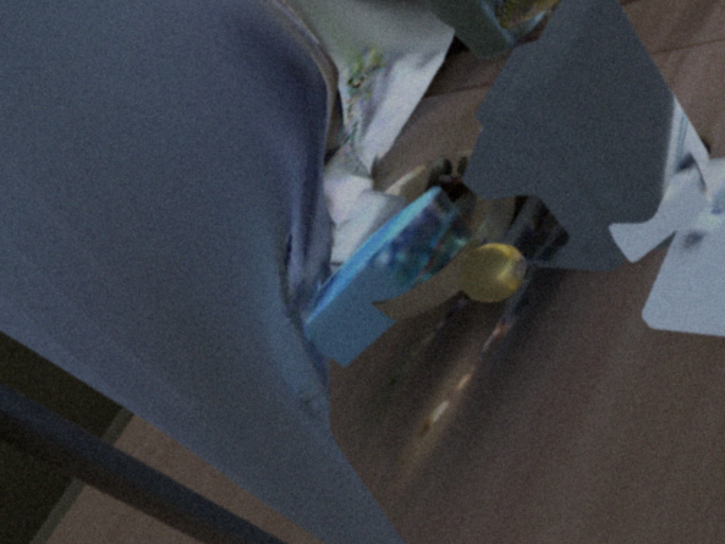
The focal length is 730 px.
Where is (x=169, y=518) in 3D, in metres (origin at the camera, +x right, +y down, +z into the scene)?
(-0.103, 0.131, 0.388)

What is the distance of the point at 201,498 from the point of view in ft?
1.325

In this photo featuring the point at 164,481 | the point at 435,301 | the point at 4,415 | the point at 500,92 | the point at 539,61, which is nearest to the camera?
the point at 4,415

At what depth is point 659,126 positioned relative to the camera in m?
0.492

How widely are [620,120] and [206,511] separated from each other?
34.4 cm

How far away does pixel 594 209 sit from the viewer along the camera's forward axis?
19.98 inches

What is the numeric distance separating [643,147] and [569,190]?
0.054m

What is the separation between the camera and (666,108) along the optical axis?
1.630 ft

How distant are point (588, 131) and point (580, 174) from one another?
0.042m

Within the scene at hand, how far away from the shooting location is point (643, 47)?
0.478m

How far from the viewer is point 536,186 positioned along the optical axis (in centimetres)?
52.0

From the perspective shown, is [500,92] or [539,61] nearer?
[539,61]

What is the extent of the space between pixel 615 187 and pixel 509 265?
115 mm

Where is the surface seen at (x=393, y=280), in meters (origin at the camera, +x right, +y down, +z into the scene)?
(0.027, 0.008, 0.650)

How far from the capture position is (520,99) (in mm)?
450

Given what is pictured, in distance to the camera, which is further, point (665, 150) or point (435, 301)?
point (435, 301)

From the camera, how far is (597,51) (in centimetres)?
44.7
